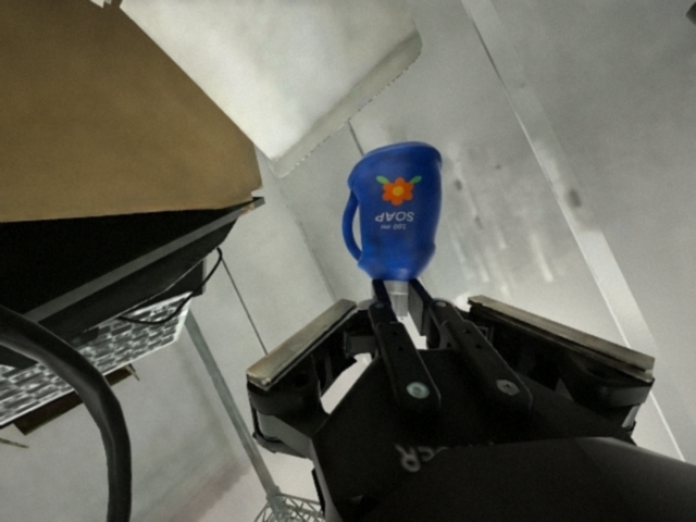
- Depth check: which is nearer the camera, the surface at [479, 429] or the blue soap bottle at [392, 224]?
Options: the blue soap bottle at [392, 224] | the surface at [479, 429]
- the surface at [479, 429]
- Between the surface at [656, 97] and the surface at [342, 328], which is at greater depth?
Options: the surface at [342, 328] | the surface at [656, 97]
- the surface at [656, 97]
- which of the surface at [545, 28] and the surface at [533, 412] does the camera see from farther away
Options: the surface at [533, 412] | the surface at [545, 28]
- the surface at [545, 28]
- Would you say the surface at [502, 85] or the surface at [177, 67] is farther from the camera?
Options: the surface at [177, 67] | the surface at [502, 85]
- the surface at [502, 85]
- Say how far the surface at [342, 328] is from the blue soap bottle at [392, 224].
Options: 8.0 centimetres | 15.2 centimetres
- 8.0 centimetres
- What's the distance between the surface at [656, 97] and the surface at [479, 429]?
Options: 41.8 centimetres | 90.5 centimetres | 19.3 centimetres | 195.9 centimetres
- 90.5 centimetres
